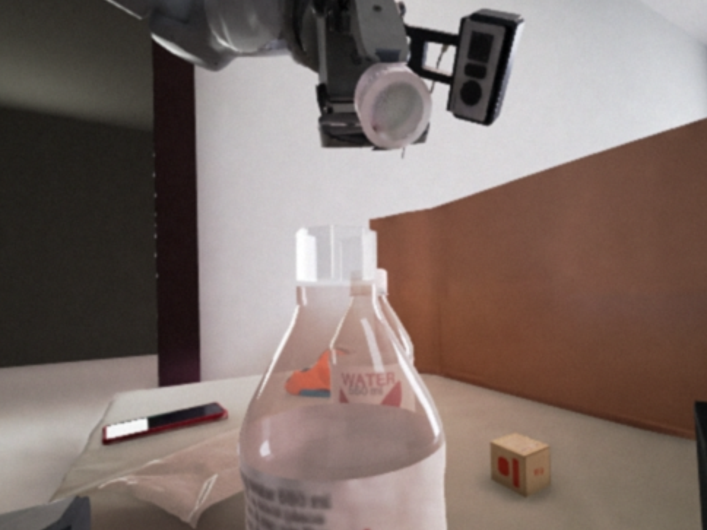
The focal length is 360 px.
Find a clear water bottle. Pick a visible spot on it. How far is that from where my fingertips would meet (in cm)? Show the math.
Where the fingertips would meet: at (386, 516), depth ≈ 8.1 cm
Clear water bottle: at (377, 527), depth ≈ 9.5 cm
Forward = object depth − fingertip depth = 9.5 − 8.1 = 1.4 cm
Right of the fingertips ≈ -0.3 cm
Down from the fingertips ≈ 1.2 cm
Distance = √(forward² + right² + down²) = √(1.4² + (-0.3)² + 1.2²) = 1.9 cm
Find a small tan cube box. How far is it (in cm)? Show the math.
Location: (516, 469)
Edge pixels: (490, 465), (550, 465)
Apparent span = 550 − 490 = 60 px
True span ≈ 6.1 cm
Depth = focal length × true span / apparent span = 360 × 6.1 / 60 = 36.6 cm
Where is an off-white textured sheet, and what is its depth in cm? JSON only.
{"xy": [176, 484], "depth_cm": 39.7}
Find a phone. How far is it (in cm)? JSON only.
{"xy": [216, 411], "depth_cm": 62.8}
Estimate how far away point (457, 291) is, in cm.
84.0
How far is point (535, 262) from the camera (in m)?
0.667
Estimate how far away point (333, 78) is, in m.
0.221
